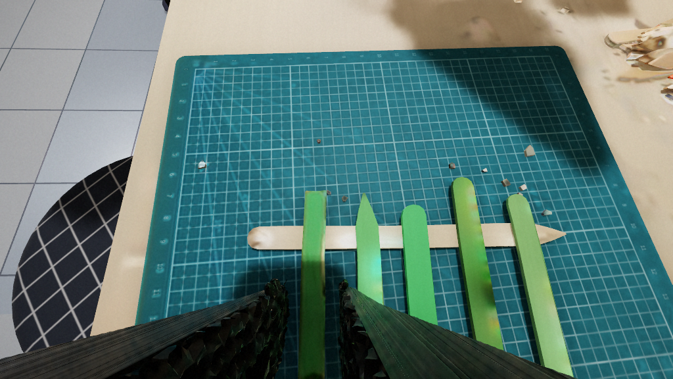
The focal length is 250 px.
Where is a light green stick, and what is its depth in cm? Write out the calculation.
Pixel: (528, 254)
Endpoints: (525, 290), (550, 283)
Size in pixels = sqrt((550 - 525)^2 + (290 - 283)^2) = 26 px
Real size ≈ 1.1 cm
Distance = focal length * real size / size in pixels = 250 * 1.1 / 26 = 10.6 cm
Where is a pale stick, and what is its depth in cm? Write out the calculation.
Pixel: (255, 239)
Endpoints: (247, 237), (302, 237)
Size in pixels = 302 - 247 = 55 px
Real size ≈ 2.3 cm
Distance = focal length * real size / size in pixels = 250 * 2.3 / 55 = 10.5 cm
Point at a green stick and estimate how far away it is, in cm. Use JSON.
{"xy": [313, 239], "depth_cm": 10.2}
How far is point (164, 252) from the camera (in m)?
0.102
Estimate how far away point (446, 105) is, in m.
0.130
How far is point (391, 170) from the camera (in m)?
0.117
